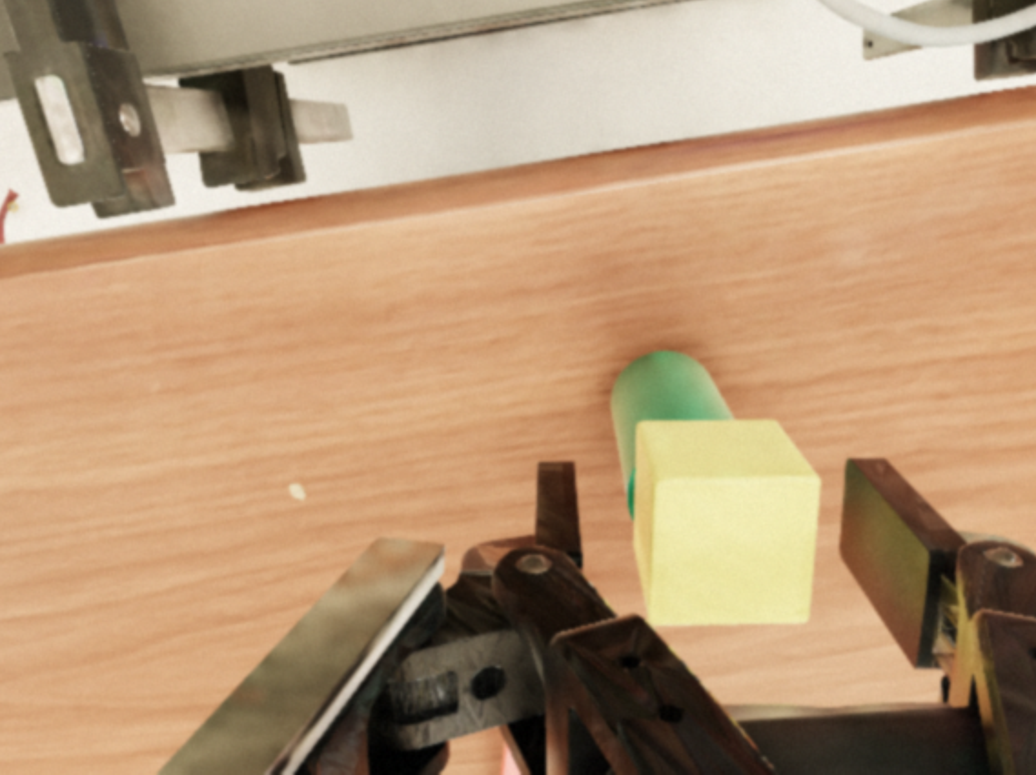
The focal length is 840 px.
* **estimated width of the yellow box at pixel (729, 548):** 1.4 in.
